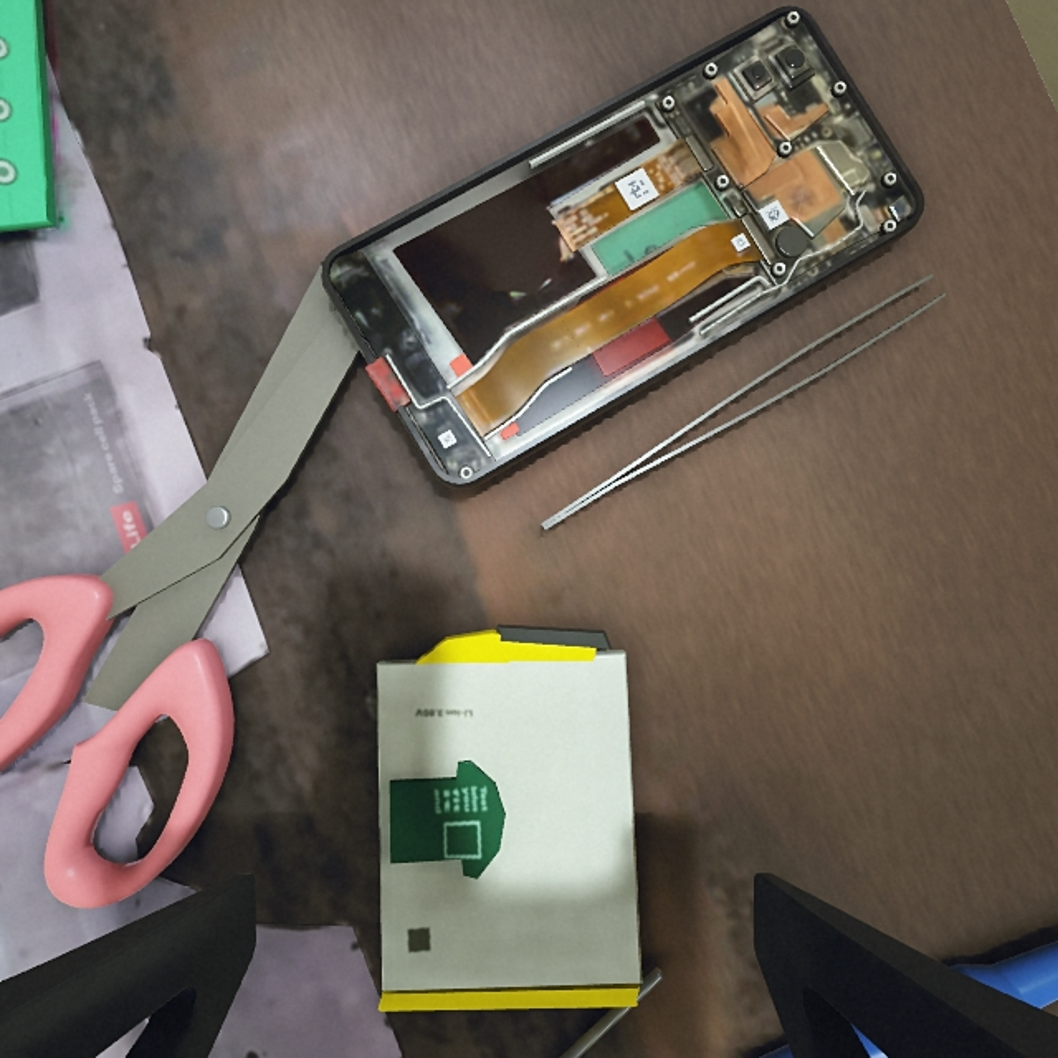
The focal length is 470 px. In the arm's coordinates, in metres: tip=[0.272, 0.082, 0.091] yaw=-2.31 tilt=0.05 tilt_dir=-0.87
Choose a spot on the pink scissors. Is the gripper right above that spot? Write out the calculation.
Pink scissors: at (167, 602)
Going straight down, the gripper lands at: (512, 774)
Offset right in the image ≈ -0.098 m
Offset up in the image ≈ 0.048 m
Image right, in the arm's axes = (cos(yaw), sin(yaw)) = (cos(-2.31), sin(-2.31)) = (-0.674, -0.739)
Image up, in the arm's axes = (-sin(yaw), cos(yaw)) = (0.739, -0.674)
Move = offset right × image right + offset up × image up = -0.098 × (-0.674, -0.739) + 0.048 × (0.739, -0.674) = (0.102, 0.040) m
New position = tip + move = (0.272, 0.082) + (0.102, 0.040) = (0.374, 0.122) m
Length of the move = √(0.102² + 0.040²) = 0.110 m
Lined up (within 0.02 m)? 0.110 ≥ 0.02, so no
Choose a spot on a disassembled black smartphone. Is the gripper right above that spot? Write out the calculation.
Disassembled black smartphone: at (605, 290)
Going straight down, the gripper lands at: (512, 774)
Offset right in the image ≈ 0.025 m
Offset up in the image ≈ 0.134 m
Image right, in the arm's axes = (cos(yaw), sin(yaw)) = (cos(-2.31), sin(-2.31)) = (-0.674, -0.739)
Image up, in the arm's axes = (-sin(yaw), cos(yaw)) = (0.739, -0.674)
Move = offset right × image right + offset up × image up = 0.025 × (-0.674, -0.739) + 0.134 × (0.739, -0.674) = (0.082, -0.109) m
New position = tip + move = (0.272, 0.082) + (0.082, -0.109) = (0.354, -0.027) m
Length of the move = √(0.082² + (-0.109)²) = 0.136 m
Lined up (within 0.02 m)? 0.136 ≥ 0.02, so no
